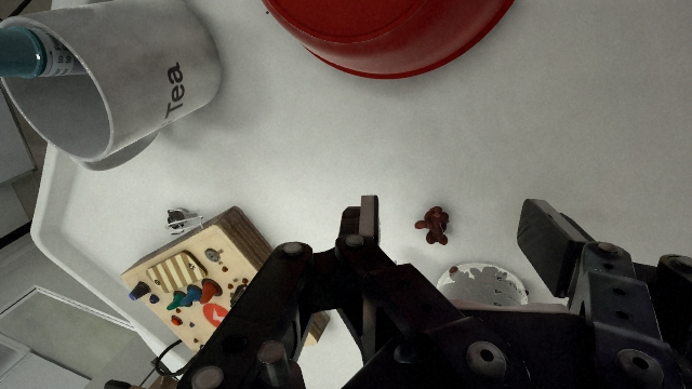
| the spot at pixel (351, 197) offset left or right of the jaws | 0.05 meters left |
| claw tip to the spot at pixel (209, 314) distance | 0.33 meters |
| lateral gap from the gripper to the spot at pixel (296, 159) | 0.09 meters left |
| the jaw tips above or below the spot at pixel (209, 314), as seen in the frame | above |
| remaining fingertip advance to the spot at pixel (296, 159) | 0.13 meters |
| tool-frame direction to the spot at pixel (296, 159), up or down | down |
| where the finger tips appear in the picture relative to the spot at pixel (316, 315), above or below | above |
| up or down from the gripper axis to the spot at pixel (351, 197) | down |
